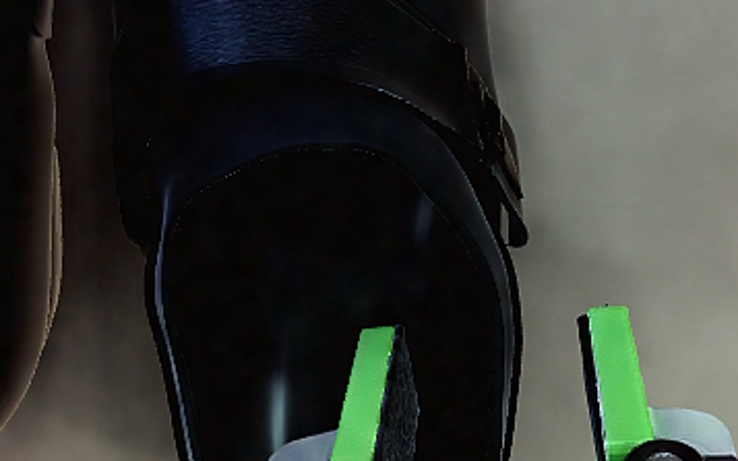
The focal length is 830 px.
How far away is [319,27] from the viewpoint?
13.9cm

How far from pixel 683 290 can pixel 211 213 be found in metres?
0.151

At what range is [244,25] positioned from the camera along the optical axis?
0.451ft

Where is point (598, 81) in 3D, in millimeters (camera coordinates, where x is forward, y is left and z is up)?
(237, -67, 44)

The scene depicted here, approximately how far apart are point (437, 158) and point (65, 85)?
0.124m

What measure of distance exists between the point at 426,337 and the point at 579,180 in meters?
0.074

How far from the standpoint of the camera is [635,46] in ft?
0.773

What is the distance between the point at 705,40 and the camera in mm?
237

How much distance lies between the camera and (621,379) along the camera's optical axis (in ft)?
0.432

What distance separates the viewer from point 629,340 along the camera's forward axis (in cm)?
14.0

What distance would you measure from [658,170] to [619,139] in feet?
0.054

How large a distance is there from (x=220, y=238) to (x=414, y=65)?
6.6cm

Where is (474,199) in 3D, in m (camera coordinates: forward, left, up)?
(0.152, -0.020, 0.006)

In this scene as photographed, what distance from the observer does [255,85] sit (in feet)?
0.443

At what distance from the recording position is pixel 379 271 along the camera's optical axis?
0.208m

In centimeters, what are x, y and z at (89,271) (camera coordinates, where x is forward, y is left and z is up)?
(23.3, 7.5, -1.1)

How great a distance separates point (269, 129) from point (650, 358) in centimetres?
17.7

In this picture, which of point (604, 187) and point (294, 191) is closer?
point (294, 191)

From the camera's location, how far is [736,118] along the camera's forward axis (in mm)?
243
